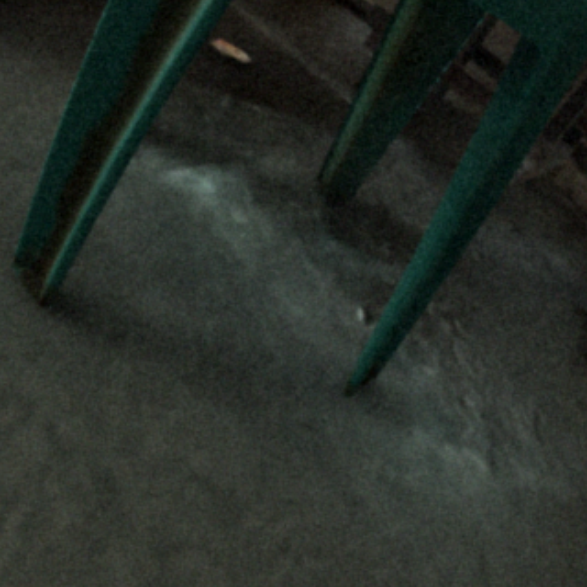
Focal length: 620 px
What distance is pixel <461, 211> from the camera at? Reply in plain English. Maybe 0.355 m.
Please tell me the depth of pixel <123, 44> as seen from the camera. Reply in plain English. Somewhere near 0.314 m.
How far from pixel <68, 210> is pixel <134, 143>? Reply in plain English. Around 0.085 m.
What's the range from the camera to pixel <389, 2>? Reply in plain English. 1.263 m.
Please determine how far apart pixel <389, 2> and pixel <461, 211> are. Reply in plain English. ~1.092 m
